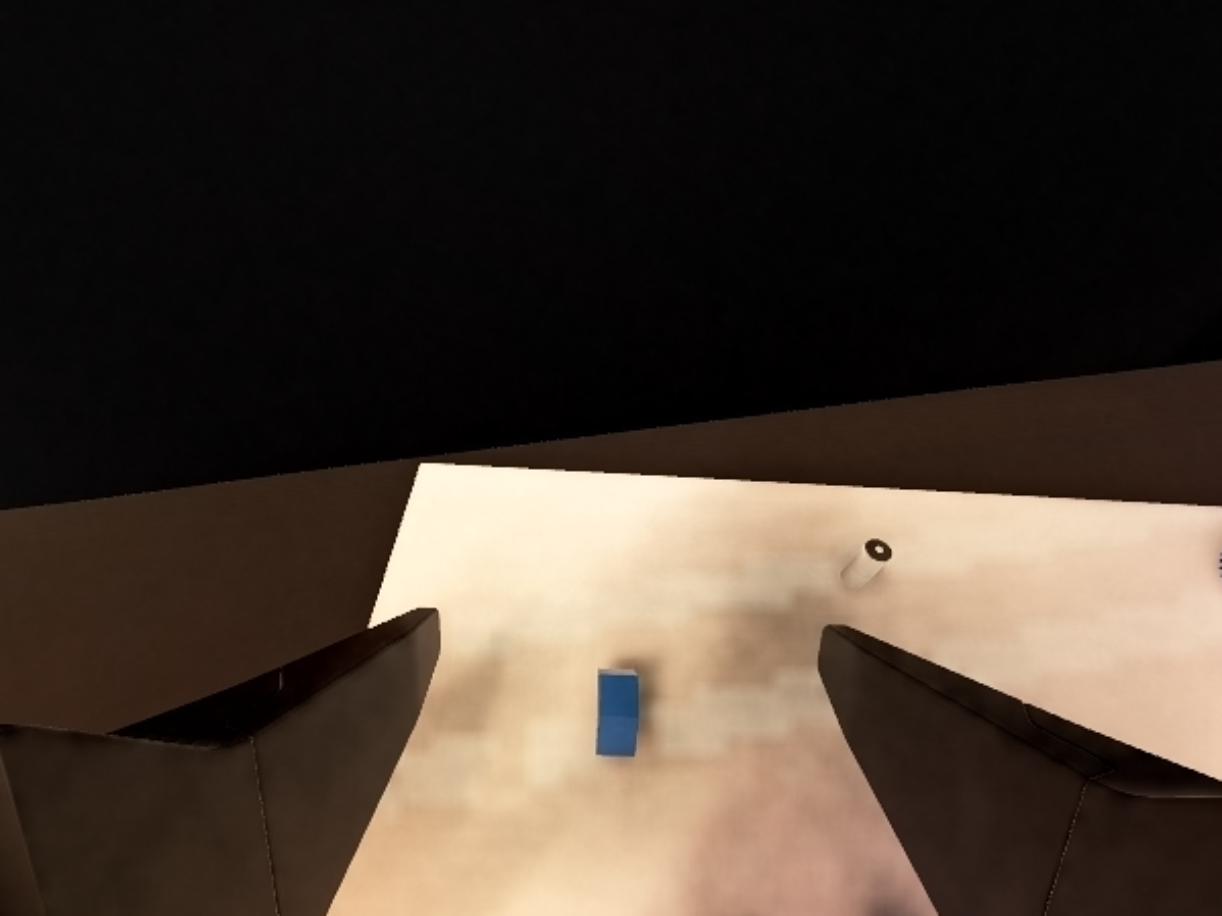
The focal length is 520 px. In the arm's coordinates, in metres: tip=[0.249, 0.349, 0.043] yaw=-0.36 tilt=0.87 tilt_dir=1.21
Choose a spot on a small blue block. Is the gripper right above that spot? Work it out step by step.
Small blue block: at (623, 727)
Going straight down, the gripper lands at: (620, 675)
Offset right in the picture ≈ 0.001 m
Offset up in the picture ≈ -0.011 m
Picture right, in the arm's axes = (cos(yaw), sin(yaw)) = (cos(-0.36), sin(-0.36)) = (0.936, -0.352)
Picture up, in the arm's axes = (-sin(yaw), cos(yaw)) = (0.352, 0.936)
Move = offset right * picture right + offset up * picture up = 0.001 * (0.936, -0.352) + (-0.011) * (0.352, 0.936) = (-0.003, -0.011) m
Goal = tip + move = (0.249, 0.349) + (-0.003, -0.011) = (0.246, 0.338) m
Distance to move = sqrt((-0.003)^2 + (-0.011)^2) = 0.011 m
Lined up (within 0.02 m)? 0.011 < 0.02, so yes
